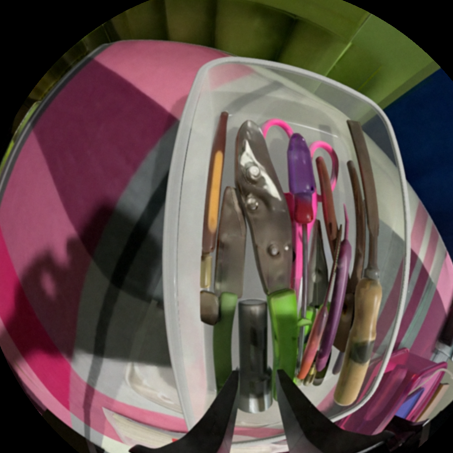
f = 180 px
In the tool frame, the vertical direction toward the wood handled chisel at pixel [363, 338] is up.
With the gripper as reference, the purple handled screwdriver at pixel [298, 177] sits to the right.
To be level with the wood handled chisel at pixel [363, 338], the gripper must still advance 11 mm.
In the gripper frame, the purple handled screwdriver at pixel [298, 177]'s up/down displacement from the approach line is 122 mm up.
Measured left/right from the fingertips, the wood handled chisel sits 80 mm to the right.
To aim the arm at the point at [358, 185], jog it 95 mm to the right and 126 mm up.
